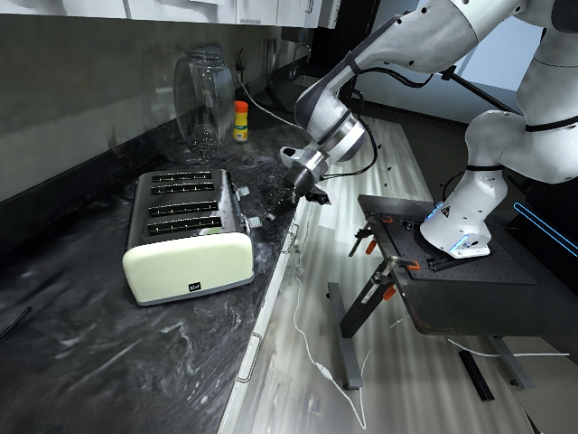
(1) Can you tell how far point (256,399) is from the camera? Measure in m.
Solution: Around 1.048 m.
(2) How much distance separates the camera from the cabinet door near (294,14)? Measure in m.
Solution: Around 1.135 m.
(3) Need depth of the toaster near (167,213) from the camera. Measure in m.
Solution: Around 0.478 m.
